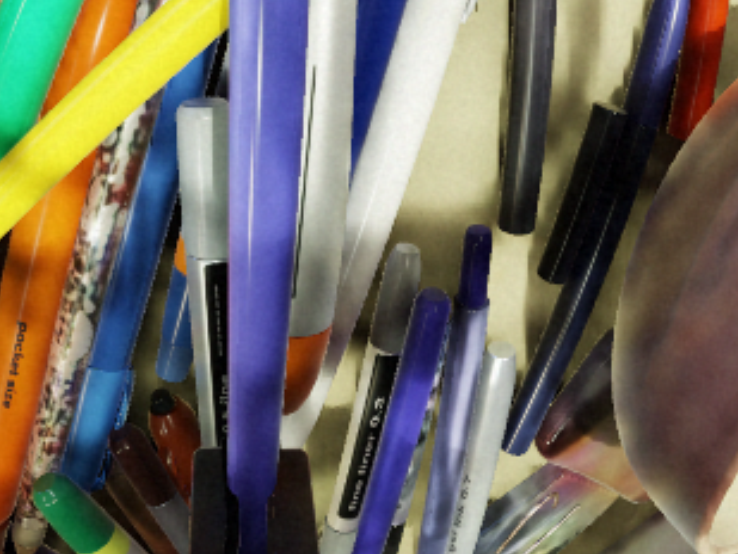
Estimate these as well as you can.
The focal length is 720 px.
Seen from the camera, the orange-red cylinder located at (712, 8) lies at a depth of 4.8 inches.
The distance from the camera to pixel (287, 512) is 4.2 inches.
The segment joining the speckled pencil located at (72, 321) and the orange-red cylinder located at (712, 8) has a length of 5.2 inches.
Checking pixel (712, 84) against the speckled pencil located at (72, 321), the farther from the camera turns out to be pixel (712, 84).
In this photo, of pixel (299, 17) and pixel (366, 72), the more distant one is pixel (366, 72).
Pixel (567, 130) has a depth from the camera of 5.4 inches.
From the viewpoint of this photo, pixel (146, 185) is 4.2 inches away.
